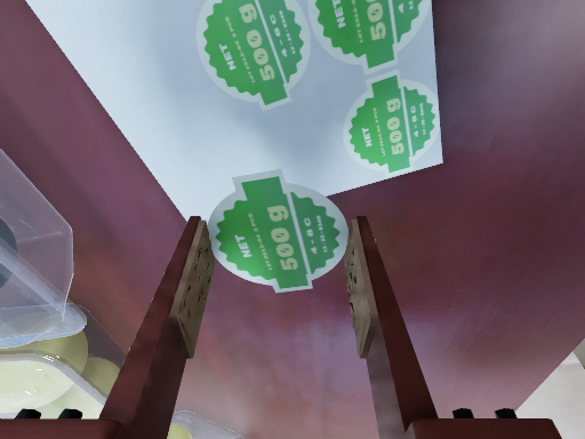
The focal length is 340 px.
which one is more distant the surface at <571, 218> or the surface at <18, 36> surface at <571, 218>
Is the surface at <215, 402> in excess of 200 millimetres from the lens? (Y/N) Y
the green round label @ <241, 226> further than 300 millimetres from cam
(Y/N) N
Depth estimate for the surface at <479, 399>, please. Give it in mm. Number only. 410
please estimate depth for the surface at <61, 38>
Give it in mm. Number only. 150
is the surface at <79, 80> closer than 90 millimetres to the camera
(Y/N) N
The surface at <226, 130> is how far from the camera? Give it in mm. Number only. 179
